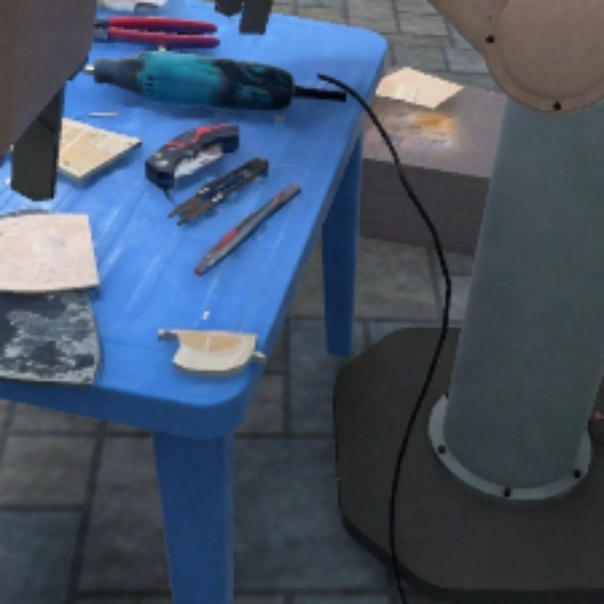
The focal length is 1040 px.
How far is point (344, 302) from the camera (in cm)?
143.9
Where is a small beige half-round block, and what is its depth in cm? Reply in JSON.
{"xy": [218, 350], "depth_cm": 76.3}
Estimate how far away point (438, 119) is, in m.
1.785
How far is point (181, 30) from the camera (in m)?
1.181
